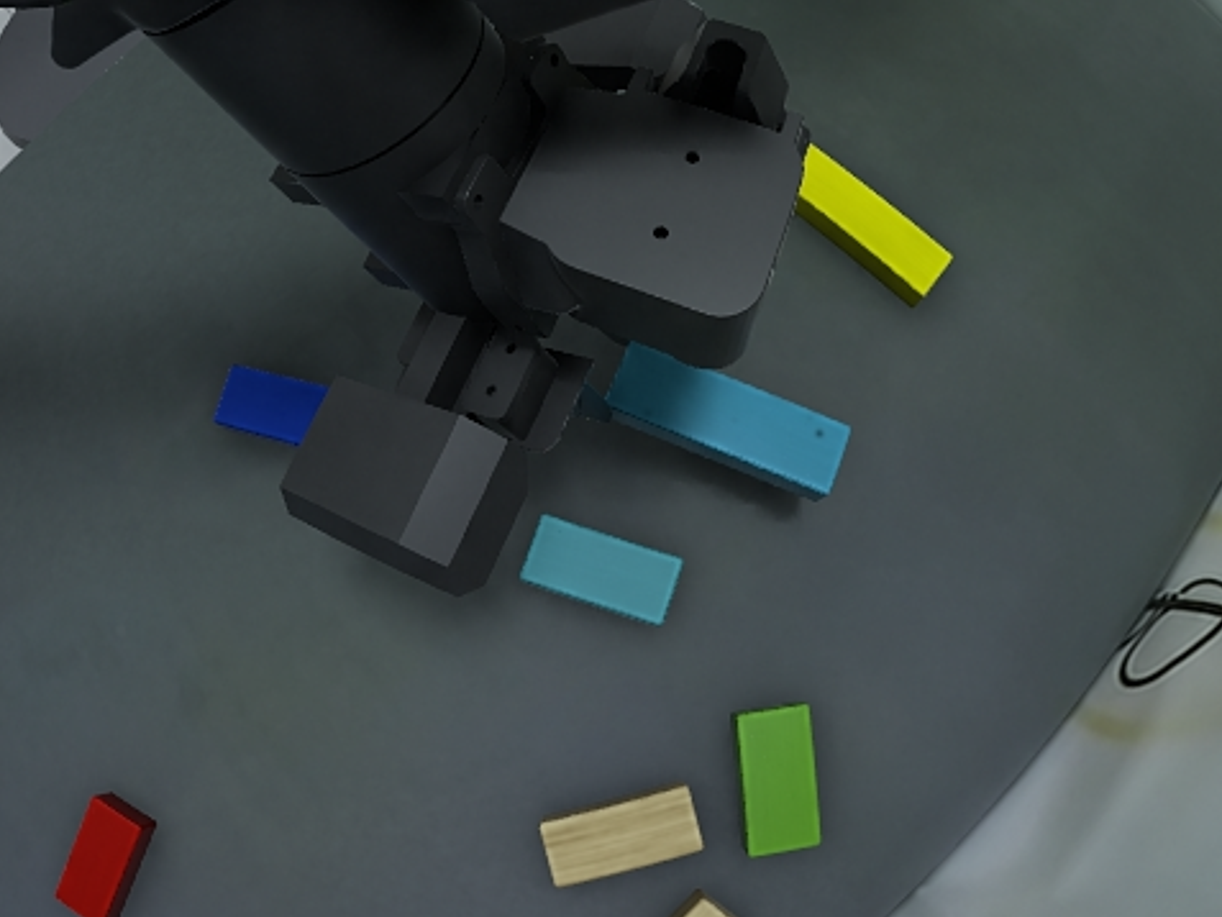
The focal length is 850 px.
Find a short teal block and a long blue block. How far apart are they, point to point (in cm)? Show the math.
Short teal block: at (613, 564), depth ≈ 30.3 cm
Long blue block: at (667, 413), depth ≈ 28.4 cm
Difference in the image plane ≈ 5.8 cm
Depth difference = 30.3 − 28.4 = 1.9 cm
Straight-line distance = √(difference in the image plane² + depth difference²) = √(5.8² + 1.9²) = 6.1 cm
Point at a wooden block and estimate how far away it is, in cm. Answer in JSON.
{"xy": [580, 851], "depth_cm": 27.0}
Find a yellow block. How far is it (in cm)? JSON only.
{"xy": [879, 239], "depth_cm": 33.2}
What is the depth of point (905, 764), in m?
0.278
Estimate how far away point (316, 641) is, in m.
0.322
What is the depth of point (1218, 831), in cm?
16.9
